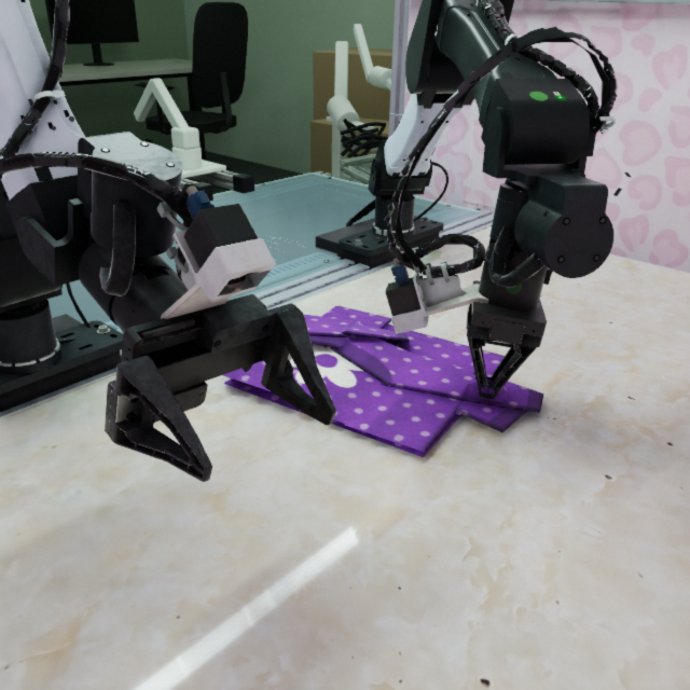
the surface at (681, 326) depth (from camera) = 0.864m
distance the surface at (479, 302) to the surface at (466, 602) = 0.271m
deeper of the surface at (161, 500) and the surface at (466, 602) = The surface at (161, 500)
